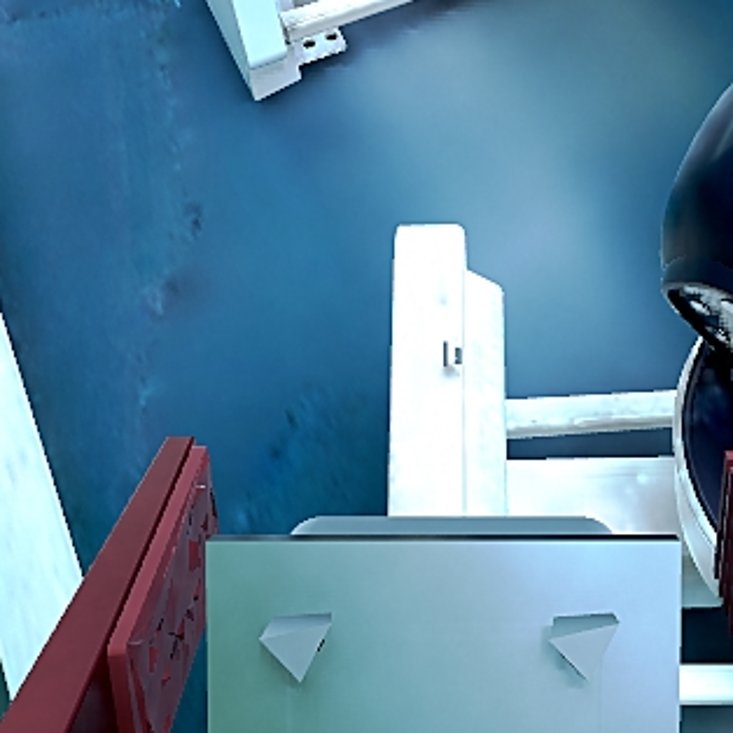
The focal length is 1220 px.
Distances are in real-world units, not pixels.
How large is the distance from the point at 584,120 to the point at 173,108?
0.669ft

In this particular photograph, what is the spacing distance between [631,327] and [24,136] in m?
0.328

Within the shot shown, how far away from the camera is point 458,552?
69 millimetres

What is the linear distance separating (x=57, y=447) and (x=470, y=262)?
0.191 m

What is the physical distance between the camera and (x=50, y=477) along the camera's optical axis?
523 millimetres

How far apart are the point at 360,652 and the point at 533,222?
451 millimetres

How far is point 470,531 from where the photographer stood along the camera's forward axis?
0.081 m

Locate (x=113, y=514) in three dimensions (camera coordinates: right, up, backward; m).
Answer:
(-0.101, -0.060, -0.505)

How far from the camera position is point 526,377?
476 mm

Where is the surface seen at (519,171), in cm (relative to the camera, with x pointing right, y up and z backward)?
(6.6, 8.4, -52.4)

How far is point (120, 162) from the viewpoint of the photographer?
59.8 cm

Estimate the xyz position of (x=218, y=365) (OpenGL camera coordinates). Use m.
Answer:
(-0.062, 0.000, -0.524)

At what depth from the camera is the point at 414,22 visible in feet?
1.915

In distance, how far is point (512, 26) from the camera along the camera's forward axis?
0.564 metres

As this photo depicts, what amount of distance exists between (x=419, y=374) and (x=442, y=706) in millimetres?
236

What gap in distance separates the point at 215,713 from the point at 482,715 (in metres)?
0.015

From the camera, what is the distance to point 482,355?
0.313m

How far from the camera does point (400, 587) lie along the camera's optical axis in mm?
70
